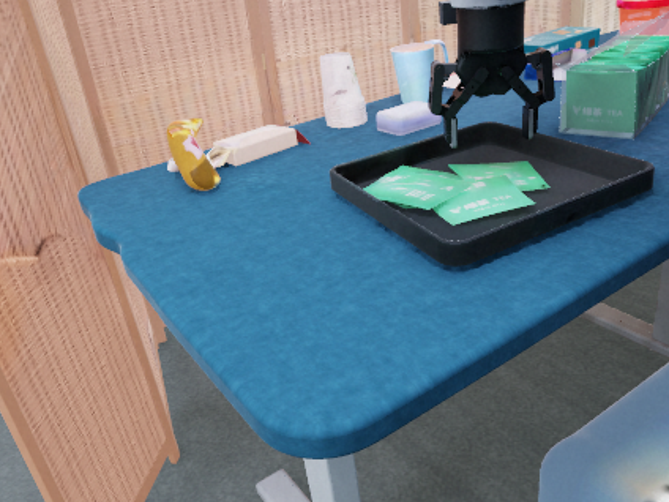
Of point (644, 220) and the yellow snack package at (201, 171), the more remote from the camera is the yellow snack package at (201, 171).
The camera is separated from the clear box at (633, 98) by 81.1 cm.
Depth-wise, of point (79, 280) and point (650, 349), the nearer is point (79, 280).
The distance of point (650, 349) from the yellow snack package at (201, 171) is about 126.6 cm.
